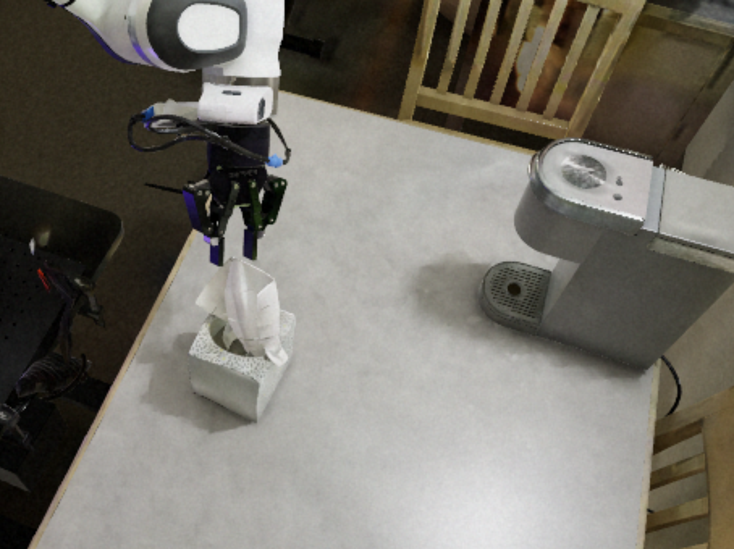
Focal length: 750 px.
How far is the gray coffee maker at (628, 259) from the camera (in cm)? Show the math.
Actual size: about 27.4 cm
Endpoints: (519, 201), (712, 305)
Apparent size = sqrt((712 - 519)^2 + (305 - 201)^2) = 219 px
Distance from the camera = focal length * actual size / apparent size = 750 * 27.4 / 219 = 93.8 cm
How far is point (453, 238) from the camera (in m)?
1.246
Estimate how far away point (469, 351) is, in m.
1.134
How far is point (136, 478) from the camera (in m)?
1.030
